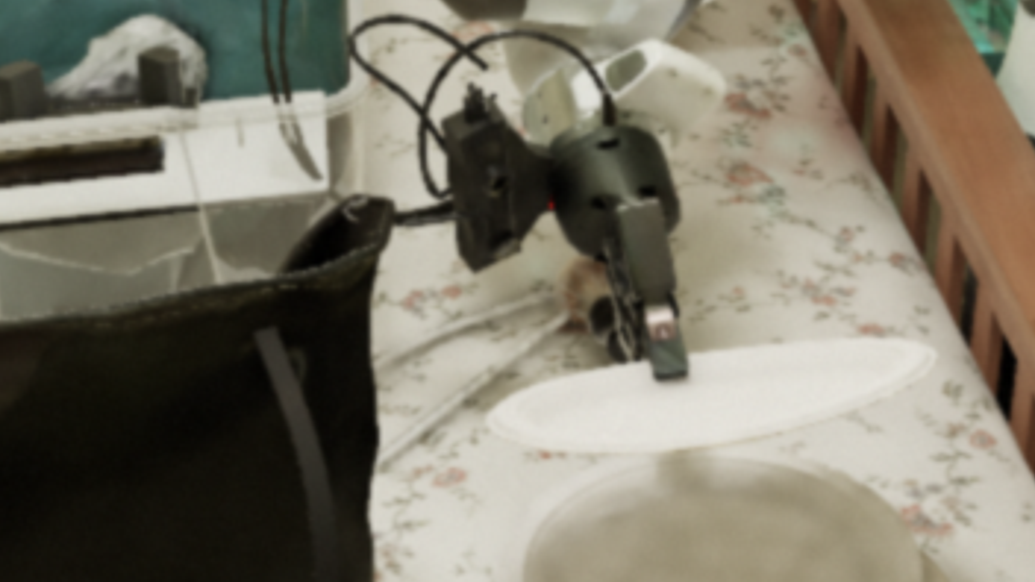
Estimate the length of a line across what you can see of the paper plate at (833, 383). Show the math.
True size ≈ 24.2 cm
Opposite edges: (488, 427), (928, 372)
Apparent size = √((928 − 488)² + (427 − 372)²) = 443 px
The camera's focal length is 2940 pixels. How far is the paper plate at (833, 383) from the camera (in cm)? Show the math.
Depth = focal length × true size ÷ apparent size = 2940 × 24.2 ÷ 443 = 160.6 cm
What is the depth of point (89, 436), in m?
1.558
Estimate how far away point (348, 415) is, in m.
1.632
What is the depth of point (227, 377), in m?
1.569
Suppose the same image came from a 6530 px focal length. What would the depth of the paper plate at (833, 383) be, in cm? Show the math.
Depth = focal length × true size ÷ apparent size = 6530 × 24.2 ÷ 443 = 356.7 cm
